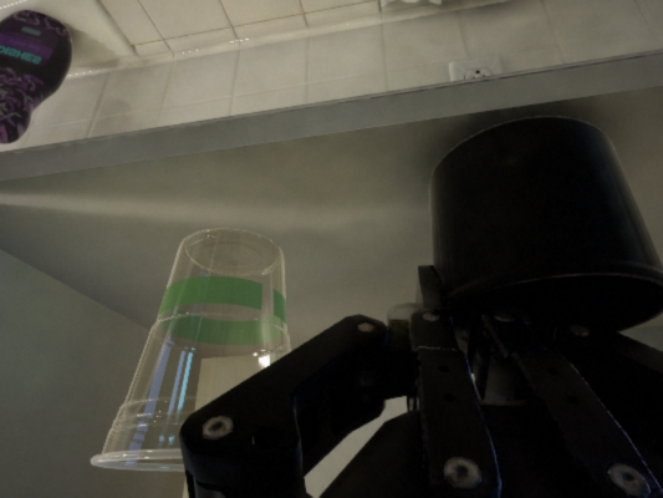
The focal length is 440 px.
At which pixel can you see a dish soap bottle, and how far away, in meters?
[35, 71], 0.619 meters

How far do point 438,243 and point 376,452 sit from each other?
0.090 metres

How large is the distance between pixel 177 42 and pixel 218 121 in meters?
0.612

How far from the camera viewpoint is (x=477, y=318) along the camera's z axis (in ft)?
0.427

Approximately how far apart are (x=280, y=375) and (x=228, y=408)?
1.4 centimetres

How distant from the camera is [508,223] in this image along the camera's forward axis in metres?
0.132

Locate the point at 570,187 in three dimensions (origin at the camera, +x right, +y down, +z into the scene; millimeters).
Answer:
(72, -19, 130)

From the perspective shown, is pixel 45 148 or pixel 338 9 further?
pixel 338 9

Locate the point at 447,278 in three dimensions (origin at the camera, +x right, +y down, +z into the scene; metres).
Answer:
(0.039, 0.010, 0.146)

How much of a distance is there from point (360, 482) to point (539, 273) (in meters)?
0.075

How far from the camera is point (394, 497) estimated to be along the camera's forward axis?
7.3 centimetres

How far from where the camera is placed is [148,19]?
0.671m

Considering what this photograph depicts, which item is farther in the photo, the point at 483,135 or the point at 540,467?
the point at 483,135

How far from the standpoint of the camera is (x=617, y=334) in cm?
11.2

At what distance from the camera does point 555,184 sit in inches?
5.18

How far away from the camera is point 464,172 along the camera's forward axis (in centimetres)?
15.2

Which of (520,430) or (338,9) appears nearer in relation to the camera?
(520,430)

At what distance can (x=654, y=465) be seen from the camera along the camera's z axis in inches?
3.05
